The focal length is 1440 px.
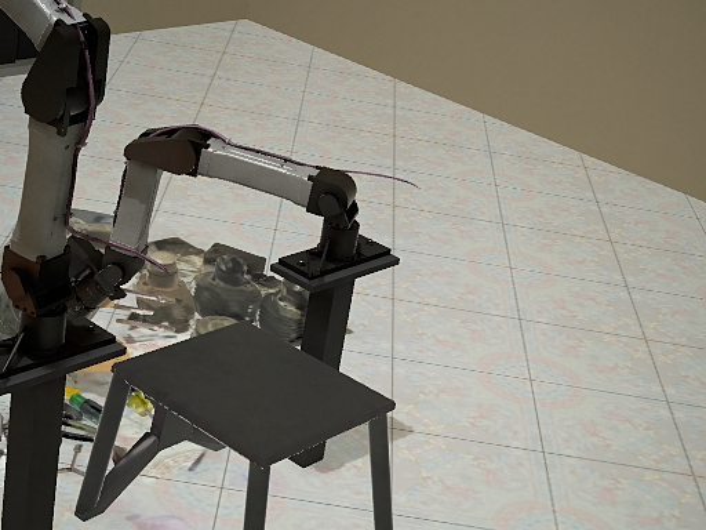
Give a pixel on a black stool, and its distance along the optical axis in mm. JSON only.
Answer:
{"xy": [246, 389], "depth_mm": 2192}

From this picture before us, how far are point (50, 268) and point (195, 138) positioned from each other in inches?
21.60

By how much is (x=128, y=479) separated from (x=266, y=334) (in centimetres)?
32.5

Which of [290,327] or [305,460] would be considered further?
[290,327]

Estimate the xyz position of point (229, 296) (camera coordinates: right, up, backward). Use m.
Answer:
(-0.258, -0.065, -3.011)

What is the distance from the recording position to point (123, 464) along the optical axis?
2.340 meters

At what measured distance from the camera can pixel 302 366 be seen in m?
2.298

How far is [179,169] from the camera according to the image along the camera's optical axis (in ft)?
7.861

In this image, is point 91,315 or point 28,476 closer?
point 28,476

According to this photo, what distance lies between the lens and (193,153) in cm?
238.1

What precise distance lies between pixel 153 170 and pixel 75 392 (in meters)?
0.480

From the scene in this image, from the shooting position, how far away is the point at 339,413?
7.138 feet

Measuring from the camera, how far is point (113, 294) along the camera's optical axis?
2561mm

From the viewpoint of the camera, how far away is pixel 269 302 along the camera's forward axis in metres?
3.006

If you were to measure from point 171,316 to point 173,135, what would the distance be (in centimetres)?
58.9

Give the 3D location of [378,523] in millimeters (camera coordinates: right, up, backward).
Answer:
(41, -418, -2328)

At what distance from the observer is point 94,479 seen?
7.467 ft

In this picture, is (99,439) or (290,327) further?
(290,327)
